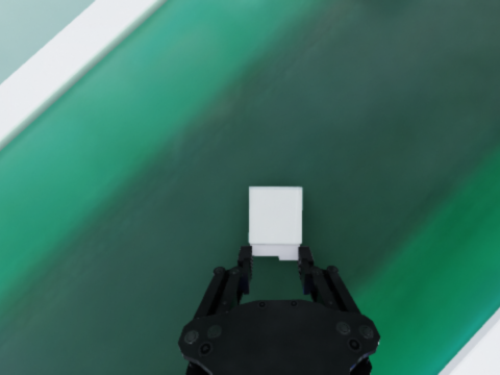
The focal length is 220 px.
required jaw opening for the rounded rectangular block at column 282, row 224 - 1.6 in
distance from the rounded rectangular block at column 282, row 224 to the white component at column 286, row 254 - 0.9 in
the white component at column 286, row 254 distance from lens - 6.4 in
